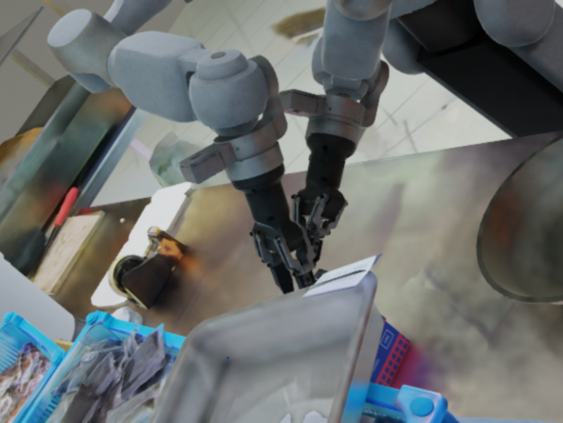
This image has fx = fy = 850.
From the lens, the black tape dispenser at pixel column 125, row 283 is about 1.7 metres away.
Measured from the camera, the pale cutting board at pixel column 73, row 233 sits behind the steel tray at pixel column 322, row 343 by 1.7 metres.
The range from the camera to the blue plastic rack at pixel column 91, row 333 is 1.0 metres.
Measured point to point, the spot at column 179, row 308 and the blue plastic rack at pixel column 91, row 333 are 0.6 metres apart.
